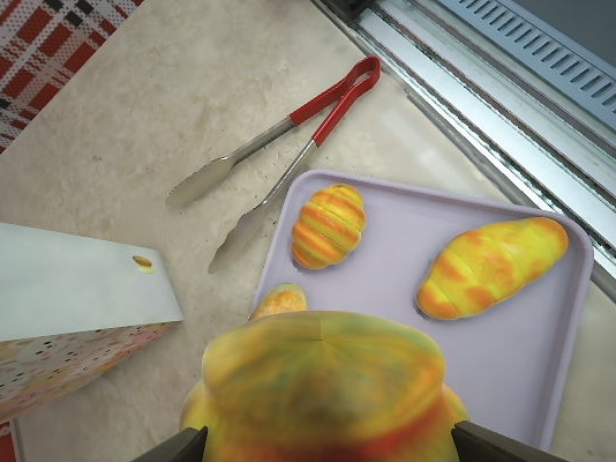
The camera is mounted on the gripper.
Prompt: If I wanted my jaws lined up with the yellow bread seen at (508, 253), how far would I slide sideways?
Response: 163 mm to the right

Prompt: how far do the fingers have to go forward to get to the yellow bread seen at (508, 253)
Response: About 158 mm

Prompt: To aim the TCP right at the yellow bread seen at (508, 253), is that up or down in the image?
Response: Up

